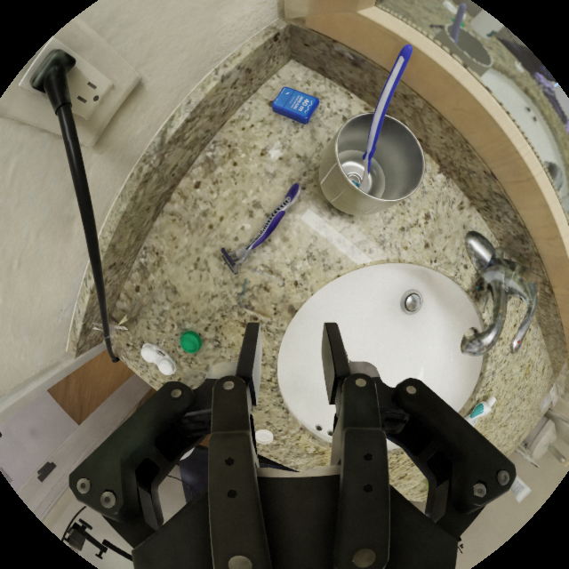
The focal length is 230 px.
Depth reading at the toothbrush located at (367, 157) (cm)?
Answer: 18.1 cm
Taking 80 cm as the threshold, is pixel (455, 400) beyond it from the camera?
Answer: No
Check whether the distance from the camera to the faucet located at (516, 277) is below 48 cm.
Answer: Yes
